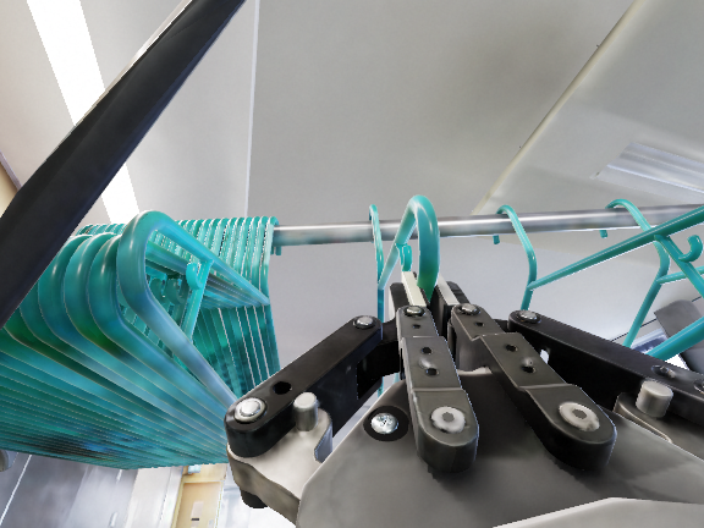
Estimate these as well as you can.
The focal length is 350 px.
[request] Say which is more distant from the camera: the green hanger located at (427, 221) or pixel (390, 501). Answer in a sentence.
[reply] The green hanger located at (427, 221) is further away.
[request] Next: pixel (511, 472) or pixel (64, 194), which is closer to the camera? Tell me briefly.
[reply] Going with pixel (64, 194).
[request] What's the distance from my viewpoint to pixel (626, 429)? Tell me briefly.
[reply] Approximately 7.3 cm.
